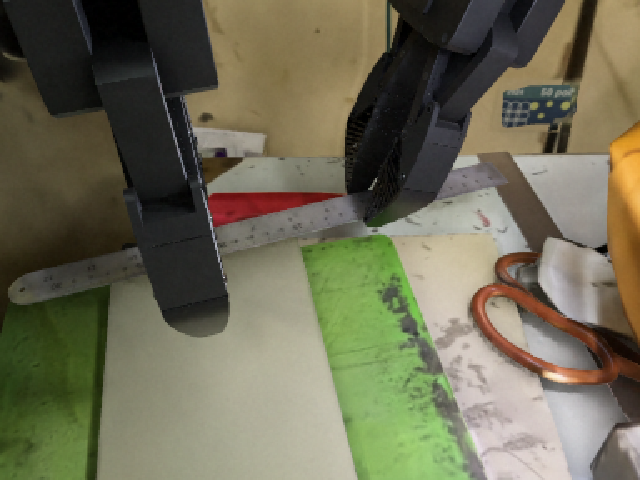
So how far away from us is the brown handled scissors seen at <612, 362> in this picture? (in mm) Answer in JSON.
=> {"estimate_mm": 355}
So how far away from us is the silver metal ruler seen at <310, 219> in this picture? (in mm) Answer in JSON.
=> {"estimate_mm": 390}
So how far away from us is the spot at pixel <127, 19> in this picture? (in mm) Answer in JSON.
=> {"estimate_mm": 186}
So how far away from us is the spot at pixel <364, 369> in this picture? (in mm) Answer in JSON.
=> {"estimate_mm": 351}
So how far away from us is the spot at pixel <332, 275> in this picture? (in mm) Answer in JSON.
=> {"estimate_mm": 405}
